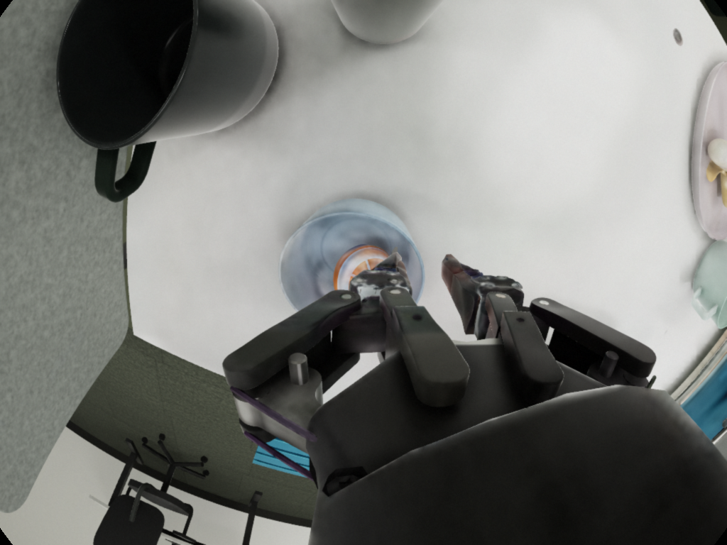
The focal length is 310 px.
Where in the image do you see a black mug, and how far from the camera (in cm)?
[123, 74], 14.7 cm

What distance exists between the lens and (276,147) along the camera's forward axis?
23.4cm

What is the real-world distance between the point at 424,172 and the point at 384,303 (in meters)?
0.173

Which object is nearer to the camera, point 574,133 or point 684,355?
point 574,133

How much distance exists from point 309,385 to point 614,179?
0.336m

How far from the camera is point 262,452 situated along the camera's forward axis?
1.665ft

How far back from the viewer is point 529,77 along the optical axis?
193 millimetres

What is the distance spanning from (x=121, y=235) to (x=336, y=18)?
1.020 ft

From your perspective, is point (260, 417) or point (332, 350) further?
point (332, 350)

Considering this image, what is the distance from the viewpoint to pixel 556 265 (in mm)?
283

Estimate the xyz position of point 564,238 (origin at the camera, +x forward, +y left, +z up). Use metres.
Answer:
(0.267, -0.207, 0.035)

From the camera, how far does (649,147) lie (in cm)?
20.6

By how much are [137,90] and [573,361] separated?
1.076 ft

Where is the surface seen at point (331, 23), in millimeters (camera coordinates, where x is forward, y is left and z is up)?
(181, 24, 192)

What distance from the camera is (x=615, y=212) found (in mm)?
247

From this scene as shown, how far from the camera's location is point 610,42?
0.160m

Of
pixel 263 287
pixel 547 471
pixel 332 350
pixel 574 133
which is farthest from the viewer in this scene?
pixel 263 287

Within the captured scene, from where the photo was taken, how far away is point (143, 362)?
1.280m
